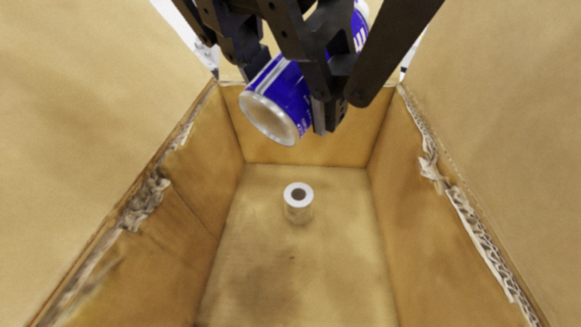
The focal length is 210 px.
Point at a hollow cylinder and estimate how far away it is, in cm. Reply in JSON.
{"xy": [301, 201], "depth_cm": 25.8}
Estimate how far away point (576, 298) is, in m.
0.084
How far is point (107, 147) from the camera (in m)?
0.141
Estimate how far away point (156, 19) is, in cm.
21.2
